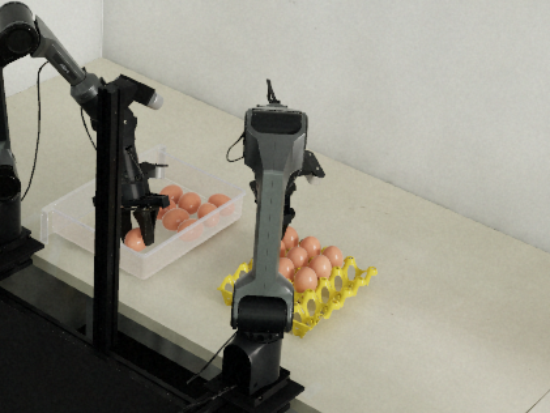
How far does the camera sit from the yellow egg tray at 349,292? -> ~2.52 meters
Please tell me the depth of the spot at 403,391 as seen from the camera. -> ~2.37 meters
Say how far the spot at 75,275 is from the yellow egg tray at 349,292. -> ~0.50 meters
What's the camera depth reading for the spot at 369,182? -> ~2.95 meters
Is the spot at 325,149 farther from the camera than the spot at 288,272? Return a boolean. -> true
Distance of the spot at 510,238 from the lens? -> ~2.81 meters
